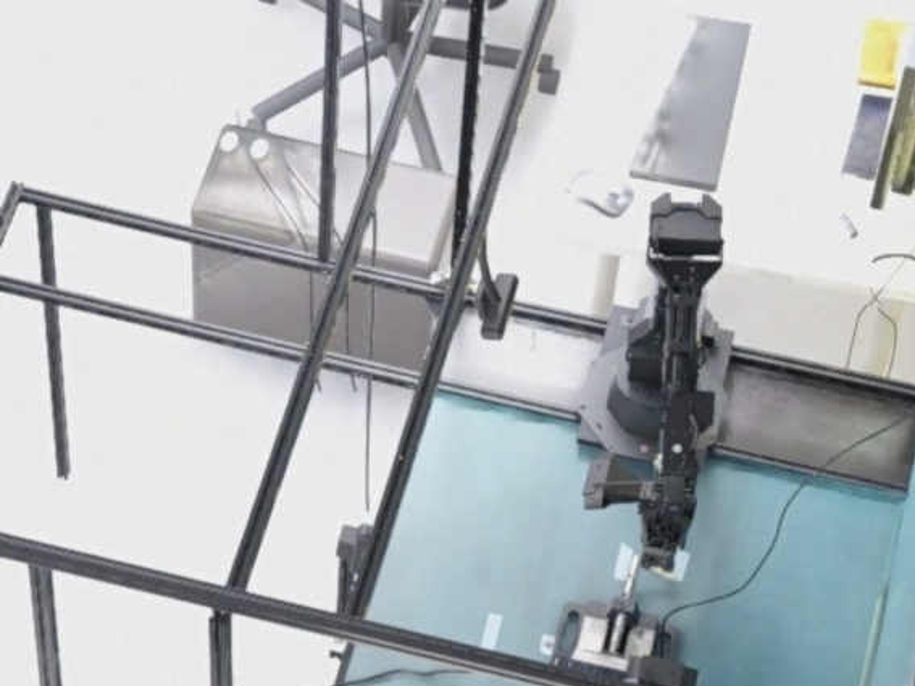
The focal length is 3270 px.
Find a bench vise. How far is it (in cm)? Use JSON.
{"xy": [594, 636], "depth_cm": 445.6}
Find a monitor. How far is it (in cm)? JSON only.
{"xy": [873, 154], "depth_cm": 502.2}
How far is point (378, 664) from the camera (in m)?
4.44
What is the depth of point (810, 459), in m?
4.69
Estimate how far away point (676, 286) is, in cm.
429.8
